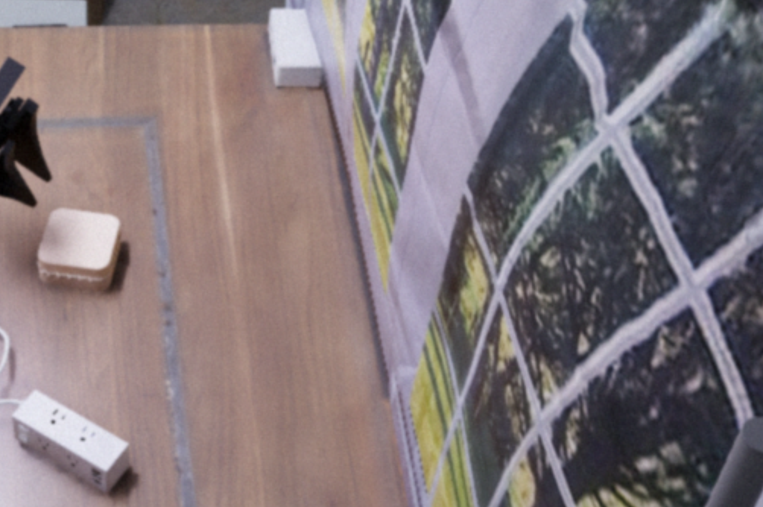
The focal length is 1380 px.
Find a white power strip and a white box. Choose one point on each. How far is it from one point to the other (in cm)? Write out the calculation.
White power strip: pixel (43, 422), depth ~ 165.0 cm
White box: pixel (288, 44), depth ~ 215.8 cm
Gap across the image ~ 57.4 cm
Depth gap = 215.8 - 165.0 = 50.8 cm
Distance = sqrt(gap across the image**2 + depth gap**2) = sqrt(57.4**2 + 50.8**2) = 76.7 cm
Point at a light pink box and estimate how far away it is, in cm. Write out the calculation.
Pixel: (93, 242)
Edge pixels: (41, 244), (118, 255)
Size in pixels = sqrt((118 - 41)**2 + (255 - 244)**2) = 78 px
Physical size ~ 10.4 cm
Depth = focal length * physical size / size in pixels = 1380 * 10.4 / 78 = 184.0 cm
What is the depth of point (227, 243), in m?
1.932
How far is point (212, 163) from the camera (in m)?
2.034
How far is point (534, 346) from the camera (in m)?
1.158
